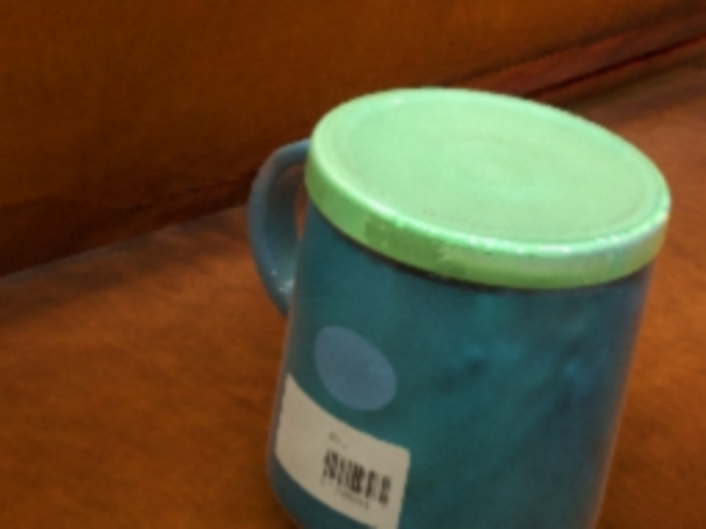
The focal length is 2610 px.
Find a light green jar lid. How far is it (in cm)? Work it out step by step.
Location: (510, 217)
Edges: (307, 158), (669, 218)
Size in pixels = sqrt((669 - 307)**2 + (218 - 158)**2) = 367 px
Actual size ~ 8.3 cm
Depth = focal length * actual size / size in pixels = 2610 * 8.3 / 367 = 59.0 cm
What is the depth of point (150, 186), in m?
0.74
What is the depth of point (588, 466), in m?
0.61
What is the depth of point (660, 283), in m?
0.78
